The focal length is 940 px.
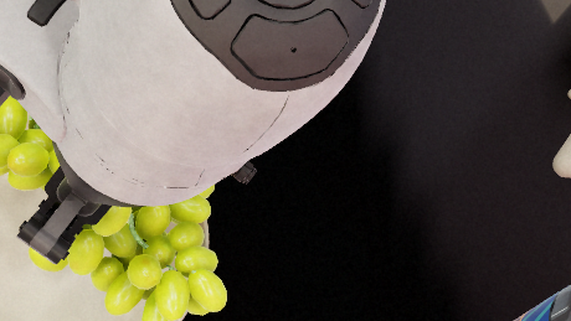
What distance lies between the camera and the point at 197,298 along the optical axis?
0.556 m

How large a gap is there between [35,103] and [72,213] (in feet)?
0.320

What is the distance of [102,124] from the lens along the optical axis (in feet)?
1.131

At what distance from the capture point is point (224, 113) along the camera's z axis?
0.277 m

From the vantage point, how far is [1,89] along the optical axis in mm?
402

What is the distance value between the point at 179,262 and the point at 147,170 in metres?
0.215

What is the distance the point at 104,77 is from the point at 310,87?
0.071 metres

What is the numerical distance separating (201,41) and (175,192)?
0.135m

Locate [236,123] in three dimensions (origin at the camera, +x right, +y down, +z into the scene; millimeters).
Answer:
(-15, -11, 283)

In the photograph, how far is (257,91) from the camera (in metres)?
0.267

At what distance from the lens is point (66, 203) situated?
0.465 meters

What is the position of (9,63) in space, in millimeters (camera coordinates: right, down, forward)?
(-109, -38, 374)

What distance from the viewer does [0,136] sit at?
21.65 inches

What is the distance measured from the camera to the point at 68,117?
364 millimetres

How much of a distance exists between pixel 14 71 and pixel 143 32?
0.127 m

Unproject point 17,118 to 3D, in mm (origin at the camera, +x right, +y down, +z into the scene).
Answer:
(-162, -26, 574)

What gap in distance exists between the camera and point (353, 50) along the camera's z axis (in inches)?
10.83
